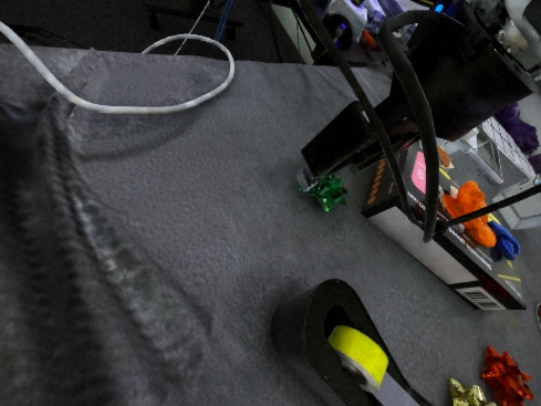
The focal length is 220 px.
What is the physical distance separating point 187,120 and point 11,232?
163mm

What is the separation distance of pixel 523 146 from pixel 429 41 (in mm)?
1127

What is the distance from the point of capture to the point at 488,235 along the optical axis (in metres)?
0.28

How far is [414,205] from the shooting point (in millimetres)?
257

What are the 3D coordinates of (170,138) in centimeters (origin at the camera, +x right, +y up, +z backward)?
(-9.7, 6.0, -21.9)

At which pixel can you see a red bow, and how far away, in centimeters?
[510,380], 25.6 centimeters

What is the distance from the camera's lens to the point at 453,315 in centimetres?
29.5

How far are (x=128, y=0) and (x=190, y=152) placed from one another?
5.432 feet

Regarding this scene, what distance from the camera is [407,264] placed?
297 millimetres

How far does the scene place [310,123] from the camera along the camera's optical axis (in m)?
0.33

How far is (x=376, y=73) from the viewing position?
523 mm

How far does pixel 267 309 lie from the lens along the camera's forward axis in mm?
188

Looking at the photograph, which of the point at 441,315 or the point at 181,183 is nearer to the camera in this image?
the point at 181,183

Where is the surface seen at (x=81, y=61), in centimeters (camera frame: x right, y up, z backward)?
(-16.4, 12.1, -20.0)

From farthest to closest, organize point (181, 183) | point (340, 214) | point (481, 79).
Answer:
point (340, 214)
point (181, 183)
point (481, 79)

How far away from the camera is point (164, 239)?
0.581 feet

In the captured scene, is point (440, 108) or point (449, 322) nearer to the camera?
point (440, 108)

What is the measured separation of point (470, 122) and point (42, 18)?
1600 mm
